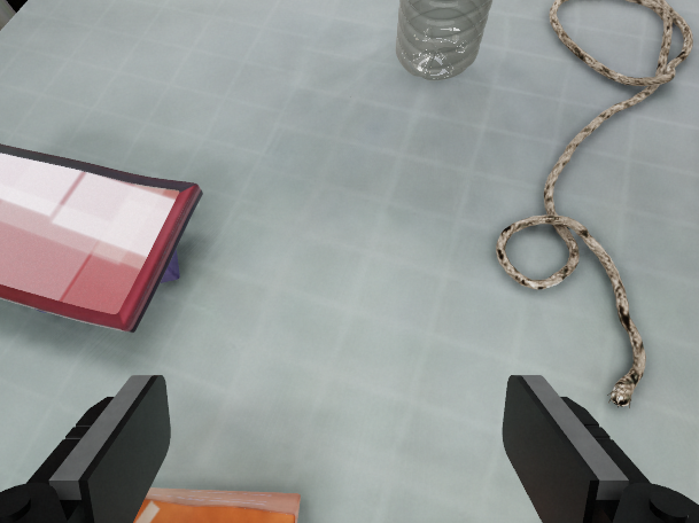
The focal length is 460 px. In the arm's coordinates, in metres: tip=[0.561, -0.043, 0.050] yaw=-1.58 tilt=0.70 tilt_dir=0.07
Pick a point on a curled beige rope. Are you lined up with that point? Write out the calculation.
Curled beige rope: pixel (619, 390)
Where the gripper would land if it went straight down: (350, 427)
Offset right in the image ~ 0.138 m
Offset up in the image ~ 0.017 m
Image right, in the arm's axes = (cos(yaw), sin(yaw)) = (cos(-1.58), sin(-1.58)) = (-0.009, -1.000)
Image up, in the arm's axes = (-sin(yaw), cos(yaw)) = (1.000, -0.009)
Move = offset right * image right + offset up * image up = 0.138 * (-0.009, -1.000) + 0.017 * (1.000, -0.009) = (0.016, -0.138) m
Target = tip + move = (0.561, -0.043) + (0.016, -0.138) = (0.577, -0.181) m
Distance to move = sqrt(0.016**2 + (-0.138)**2) = 0.139 m
Lined up (within 0.02 m)? 0.139 >= 0.02, so no
